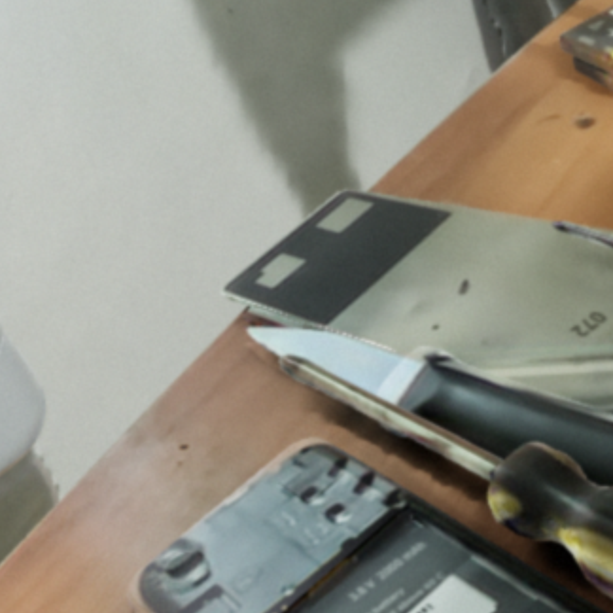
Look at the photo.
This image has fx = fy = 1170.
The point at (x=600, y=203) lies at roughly 347mm from the camera.
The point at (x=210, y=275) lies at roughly 683mm from the camera.
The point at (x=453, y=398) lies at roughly 272mm from the camera.
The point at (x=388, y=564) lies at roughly 247mm from the camera.
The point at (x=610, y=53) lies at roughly 396mm from the camera.
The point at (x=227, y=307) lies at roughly 695mm from the camera.
